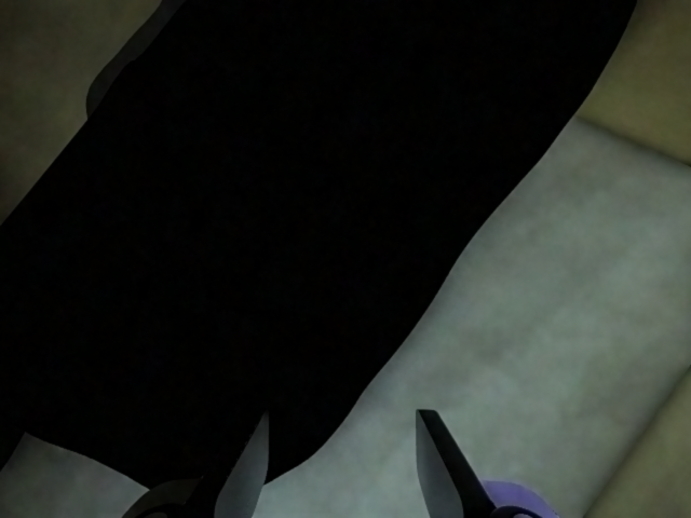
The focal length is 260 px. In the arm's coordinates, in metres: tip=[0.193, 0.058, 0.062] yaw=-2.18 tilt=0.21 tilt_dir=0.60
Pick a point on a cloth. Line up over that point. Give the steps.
Cloth: pixel (165, 7)
Where the gripper would land: (364, 376)
Error right in the image ≈ -0.117 m
Error up in the image ≈ 0.226 m
Image right, in the arm's axes = (cos(yaw), sin(yaw)) = (cos(-2.18), sin(-2.18)) = (-0.572, -0.820)
Image up, in the arm's axes = (-sin(yaw), cos(yaw)) = (0.820, -0.572)
Move = error right × image right + error up × image up = -0.117 × (-0.572, -0.820) + 0.226 × (0.820, -0.572) = (0.252, -0.033) m
New position = tip + move = (0.193, 0.058) + (0.252, -0.033) = (0.445, 0.025) m
Length of the move = √(0.252² + (-0.033)²) = 0.254 m
Lined up before the move (within 0.02 m)? 0.254 ≥ 0.02, so no
